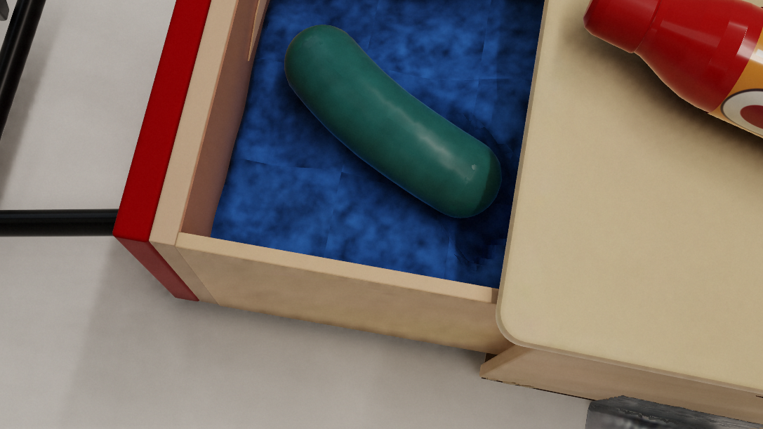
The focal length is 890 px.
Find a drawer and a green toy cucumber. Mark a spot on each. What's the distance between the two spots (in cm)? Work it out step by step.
Drawer: at (172, 208), depth ≈ 22.2 cm
Green toy cucumber: at (465, 185), depth ≈ 24.7 cm
Gap across the image ≈ 7.5 cm
Depth gap = 24.7 - 22.2 = 2.5 cm
Straight-line distance = sqrt(gap across the image^2 + depth gap^2) = sqrt(7.5^2 + 2.5^2) = 7.9 cm
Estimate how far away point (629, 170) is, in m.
0.228
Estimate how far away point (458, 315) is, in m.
0.247
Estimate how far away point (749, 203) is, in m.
0.228
